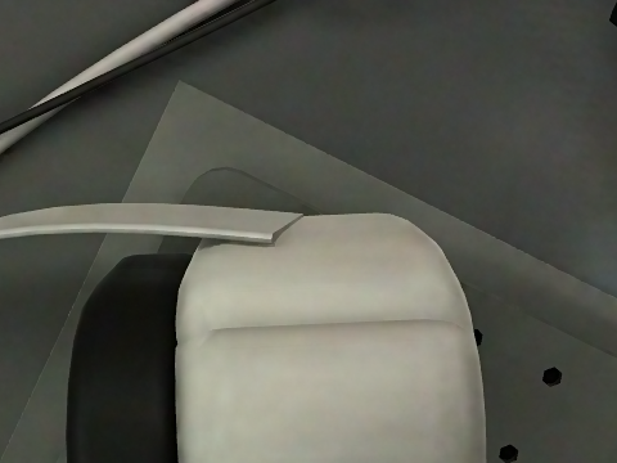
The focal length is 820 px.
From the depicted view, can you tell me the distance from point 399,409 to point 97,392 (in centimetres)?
5.2

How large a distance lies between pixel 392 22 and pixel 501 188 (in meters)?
0.056

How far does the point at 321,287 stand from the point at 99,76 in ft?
0.350

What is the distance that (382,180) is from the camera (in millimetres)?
234

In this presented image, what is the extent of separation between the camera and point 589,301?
9.47 inches

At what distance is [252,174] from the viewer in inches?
9.06

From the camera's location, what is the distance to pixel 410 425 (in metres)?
0.135

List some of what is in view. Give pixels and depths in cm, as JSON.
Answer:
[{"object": "headset", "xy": [153, 351], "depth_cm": 14.4}]

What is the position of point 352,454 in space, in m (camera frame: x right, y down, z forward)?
(0.007, 0.037, 0.134)

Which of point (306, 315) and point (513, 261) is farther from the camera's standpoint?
point (513, 261)

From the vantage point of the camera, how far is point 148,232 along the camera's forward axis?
158mm

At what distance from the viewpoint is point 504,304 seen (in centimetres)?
22.8

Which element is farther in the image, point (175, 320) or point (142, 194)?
point (142, 194)

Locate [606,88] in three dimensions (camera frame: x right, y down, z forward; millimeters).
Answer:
(84, -40, 233)

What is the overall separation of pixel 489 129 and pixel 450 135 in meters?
0.011

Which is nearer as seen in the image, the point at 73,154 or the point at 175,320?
the point at 175,320

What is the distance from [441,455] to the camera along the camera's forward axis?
0.135 metres

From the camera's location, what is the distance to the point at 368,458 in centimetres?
13.5
